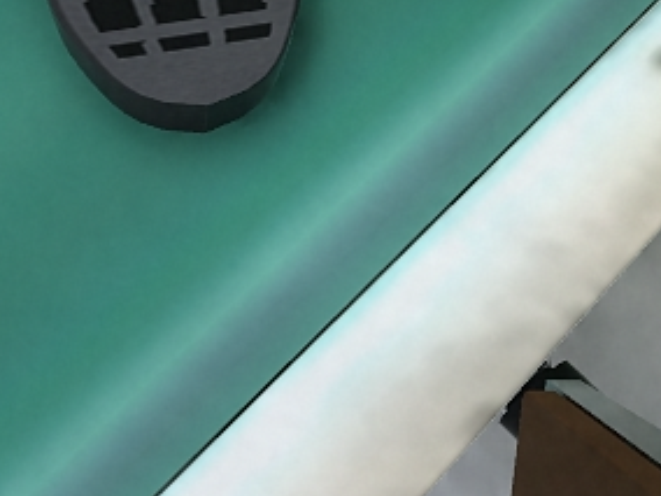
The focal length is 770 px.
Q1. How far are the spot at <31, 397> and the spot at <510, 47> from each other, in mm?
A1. 133mm

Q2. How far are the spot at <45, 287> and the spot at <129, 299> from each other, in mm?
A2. 17mm

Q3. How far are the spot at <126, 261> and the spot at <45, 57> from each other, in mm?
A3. 52mm

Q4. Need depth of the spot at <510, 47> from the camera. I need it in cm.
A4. 19.0cm

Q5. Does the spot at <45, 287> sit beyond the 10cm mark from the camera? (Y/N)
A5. Y

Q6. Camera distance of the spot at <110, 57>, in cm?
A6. 15.4cm

